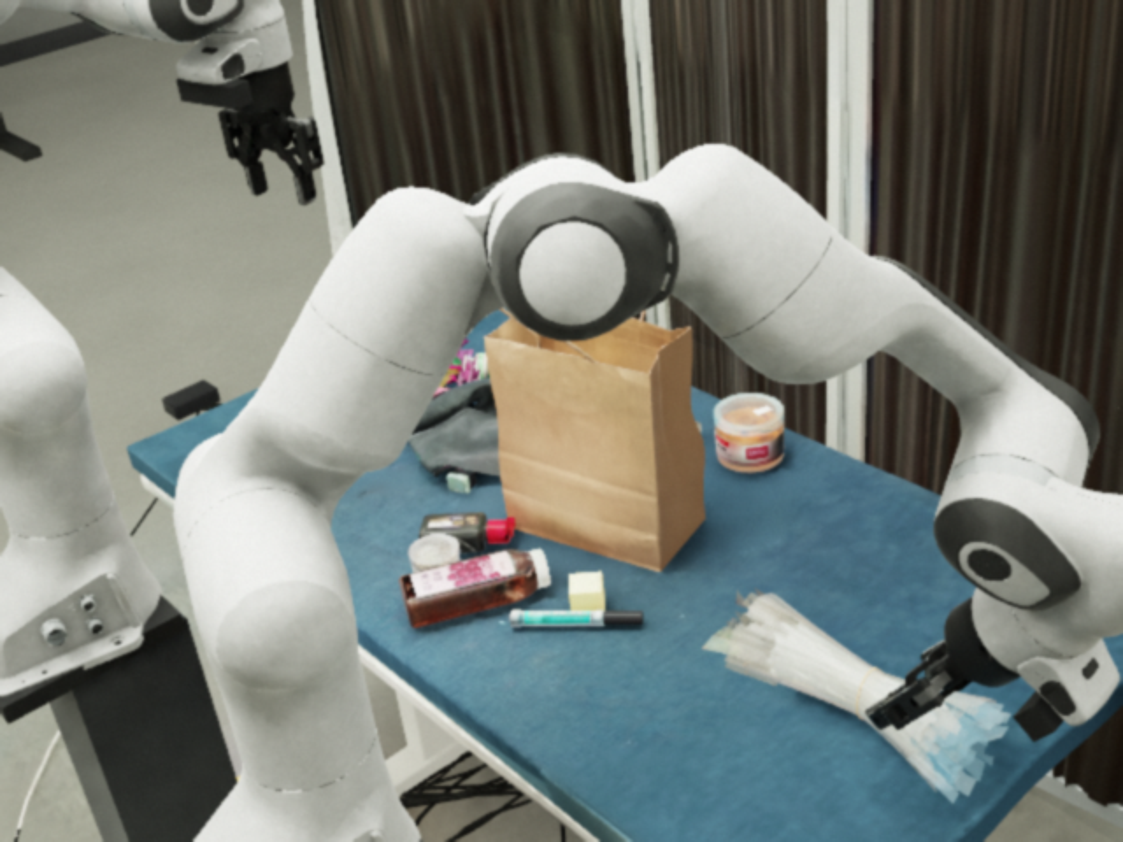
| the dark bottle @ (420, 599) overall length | 0.14 m |
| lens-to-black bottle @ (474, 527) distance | 1.60 m |
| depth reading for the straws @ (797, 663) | 1.34 m |
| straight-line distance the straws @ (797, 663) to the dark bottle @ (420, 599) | 0.40 m |
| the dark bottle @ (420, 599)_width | 0.06 m |
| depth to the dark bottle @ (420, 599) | 1.49 m |
